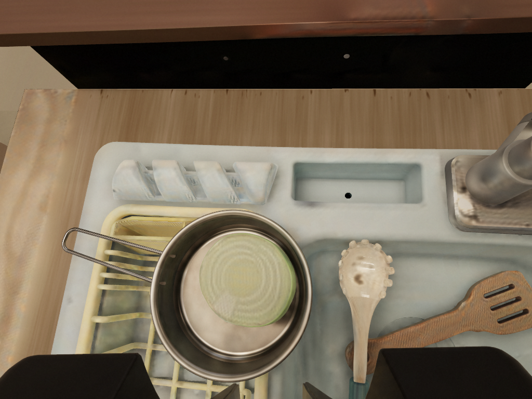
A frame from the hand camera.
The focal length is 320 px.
Looking at the point at column 466, row 336 and the spaghetti spoon seen at column 362, row 262, the one closer to the robot's fingers is the spaghetti spoon seen at column 362, row 262.
To bring the tool in line with the brown wooden slotted spatula seen at column 431, row 331, nudge it right.
To line the gripper up with the green toy vegetable seen at column 265, row 294, it should move 0.3 centimetres left and 2.0 centimetres up.
To point right at the point at column 341, row 247, I need to shift 5.8 centimetres right and 0.7 centimetres up.
For the fingers to line up with the point at column 453, row 340, the hand should shift 14.7 centimetres right.
The gripper's remaining advance to be level with the brown wooden slotted spatula seen at column 431, row 331 is 9.4 centimetres.
